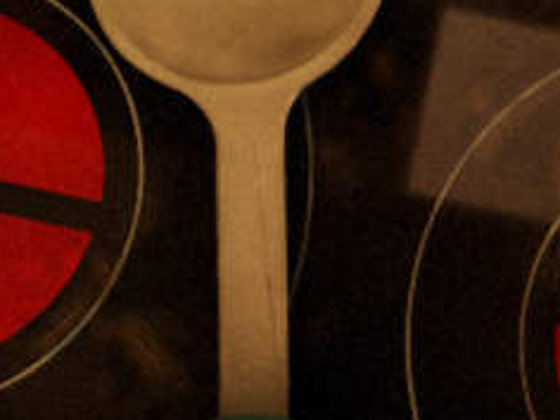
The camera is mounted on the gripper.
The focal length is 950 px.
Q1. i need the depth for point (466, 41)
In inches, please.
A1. Roughly 5.2 in

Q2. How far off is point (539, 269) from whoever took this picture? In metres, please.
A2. Roughly 0.126 m

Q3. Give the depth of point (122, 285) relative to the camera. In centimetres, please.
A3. Roughly 12.8 cm

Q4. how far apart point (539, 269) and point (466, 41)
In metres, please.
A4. Roughly 0.033 m

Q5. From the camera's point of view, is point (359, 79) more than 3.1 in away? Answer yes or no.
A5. Yes

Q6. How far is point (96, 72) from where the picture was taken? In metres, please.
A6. Roughly 0.133 m

